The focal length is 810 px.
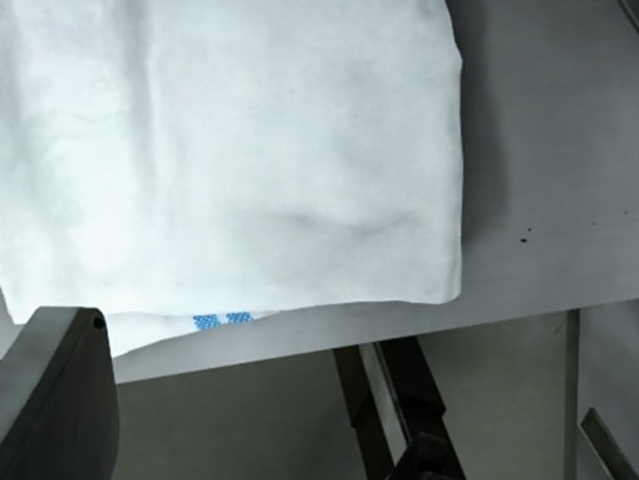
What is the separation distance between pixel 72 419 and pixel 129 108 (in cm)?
22.5

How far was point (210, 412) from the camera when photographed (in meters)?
1.526

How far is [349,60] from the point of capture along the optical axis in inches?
11.40

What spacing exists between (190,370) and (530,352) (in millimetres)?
1270

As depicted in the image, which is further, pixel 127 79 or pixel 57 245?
pixel 57 245

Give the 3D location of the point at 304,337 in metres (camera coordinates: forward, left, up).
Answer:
(0.374, 0.007, -0.045)

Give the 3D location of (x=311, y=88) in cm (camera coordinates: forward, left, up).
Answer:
(29.3, 0.3, 5.5)

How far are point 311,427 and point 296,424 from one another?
0.103 feet

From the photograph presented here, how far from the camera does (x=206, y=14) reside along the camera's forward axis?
280 millimetres

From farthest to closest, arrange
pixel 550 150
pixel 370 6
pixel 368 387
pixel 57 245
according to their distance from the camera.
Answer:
pixel 368 387 → pixel 550 150 → pixel 57 245 → pixel 370 6

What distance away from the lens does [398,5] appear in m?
0.280

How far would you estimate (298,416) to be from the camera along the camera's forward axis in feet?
5.093

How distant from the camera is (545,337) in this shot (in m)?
1.534

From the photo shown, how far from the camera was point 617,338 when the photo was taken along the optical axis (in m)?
1.242

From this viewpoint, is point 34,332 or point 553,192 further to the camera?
point 553,192

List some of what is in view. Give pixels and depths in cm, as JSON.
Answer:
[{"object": "folded white towel", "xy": [281, 81], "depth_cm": 29.1}]

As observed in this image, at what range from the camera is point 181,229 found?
32.2 centimetres

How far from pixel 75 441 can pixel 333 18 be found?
21.9 cm
